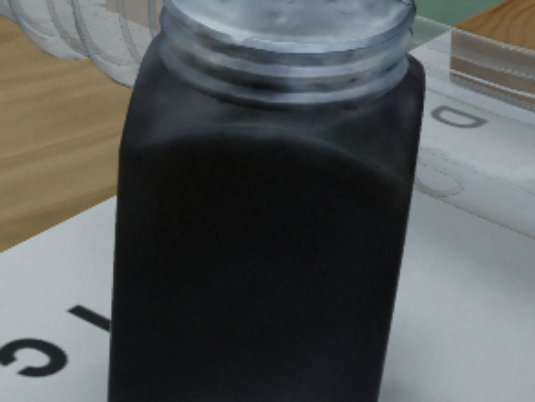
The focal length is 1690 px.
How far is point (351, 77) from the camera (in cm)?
19.3
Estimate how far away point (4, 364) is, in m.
0.248
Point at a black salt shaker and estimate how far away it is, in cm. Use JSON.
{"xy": [293, 106], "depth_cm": 19.3}
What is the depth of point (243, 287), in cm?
20.4
